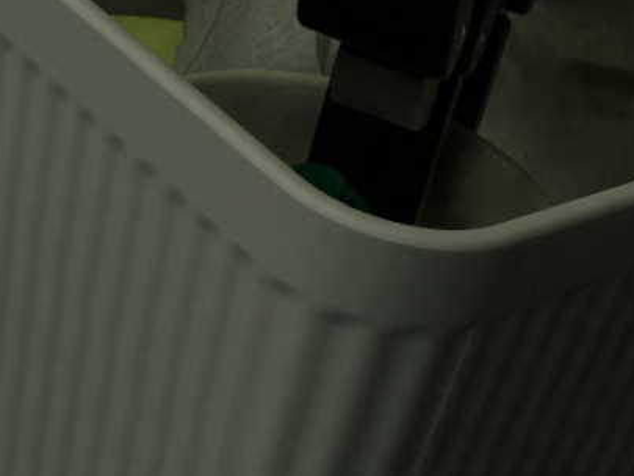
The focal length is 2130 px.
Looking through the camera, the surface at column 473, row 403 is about 28 centimetres away.
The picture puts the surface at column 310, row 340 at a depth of 26 centimetres.
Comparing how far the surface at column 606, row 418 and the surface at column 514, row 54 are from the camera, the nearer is the surface at column 606, row 418.
